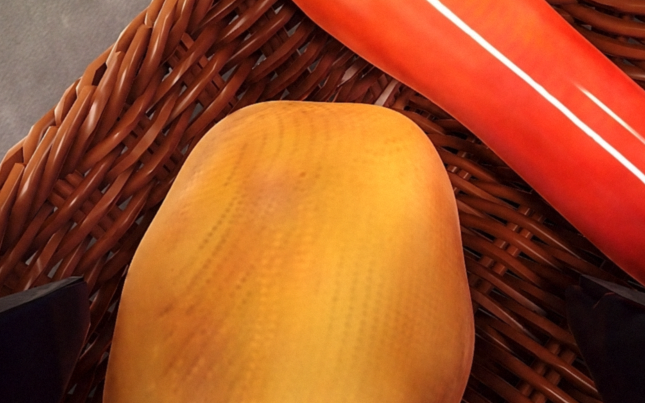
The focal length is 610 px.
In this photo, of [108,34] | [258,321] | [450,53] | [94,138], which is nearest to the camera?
[258,321]

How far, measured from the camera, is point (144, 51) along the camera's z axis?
128mm

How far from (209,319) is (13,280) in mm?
63

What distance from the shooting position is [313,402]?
82mm

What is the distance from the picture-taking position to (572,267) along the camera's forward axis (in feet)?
0.43

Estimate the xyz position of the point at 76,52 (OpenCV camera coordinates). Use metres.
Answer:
(-0.094, -0.056, 0.231)

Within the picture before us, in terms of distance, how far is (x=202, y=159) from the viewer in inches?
4.10

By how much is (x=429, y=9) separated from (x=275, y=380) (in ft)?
0.22

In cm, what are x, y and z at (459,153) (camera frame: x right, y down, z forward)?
(3.5, -1.2, 15.3)

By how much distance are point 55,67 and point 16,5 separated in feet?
0.16

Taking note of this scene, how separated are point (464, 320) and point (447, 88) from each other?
0.136 ft

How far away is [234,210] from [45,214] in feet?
0.19

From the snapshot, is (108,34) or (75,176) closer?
(75,176)

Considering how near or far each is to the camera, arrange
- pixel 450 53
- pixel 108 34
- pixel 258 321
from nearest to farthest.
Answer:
pixel 258 321 < pixel 450 53 < pixel 108 34

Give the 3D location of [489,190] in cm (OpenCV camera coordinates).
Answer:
(4.0, -0.3, 14.6)

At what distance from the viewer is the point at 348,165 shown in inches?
3.76

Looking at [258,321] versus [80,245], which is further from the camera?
[80,245]

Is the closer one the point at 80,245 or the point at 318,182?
the point at 318,182

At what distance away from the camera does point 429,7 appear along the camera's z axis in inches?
4.14

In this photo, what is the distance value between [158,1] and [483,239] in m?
0.09

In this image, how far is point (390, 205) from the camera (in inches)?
3.71

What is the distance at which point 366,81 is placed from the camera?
0.16m

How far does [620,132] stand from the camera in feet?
0.33
